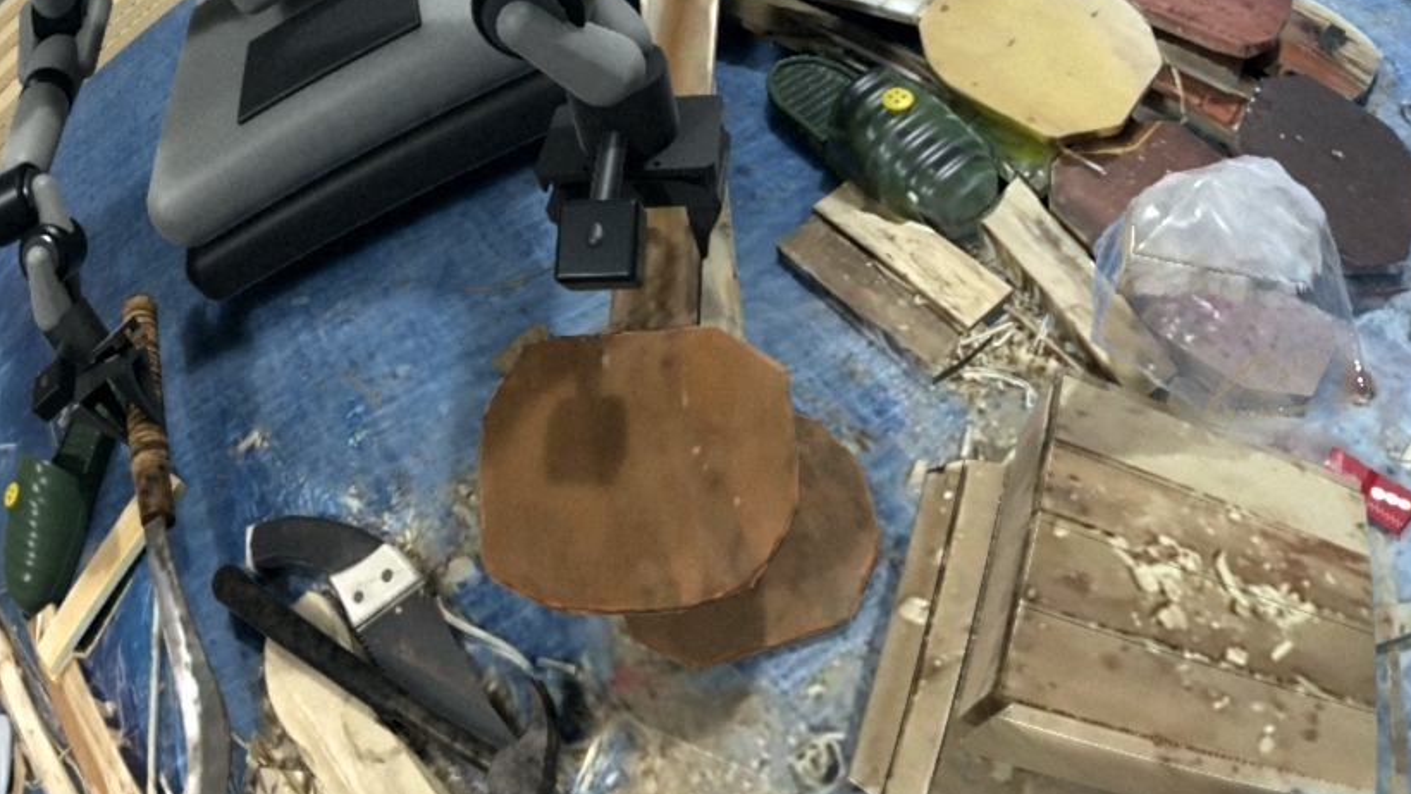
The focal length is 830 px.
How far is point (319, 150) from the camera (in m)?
0.650
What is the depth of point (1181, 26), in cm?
67.0
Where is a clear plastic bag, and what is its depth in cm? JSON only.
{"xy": [1263, 340], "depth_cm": 45.5}
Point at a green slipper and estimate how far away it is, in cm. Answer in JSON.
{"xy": [826, 109], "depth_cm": 75.7}
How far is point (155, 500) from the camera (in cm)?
56.7
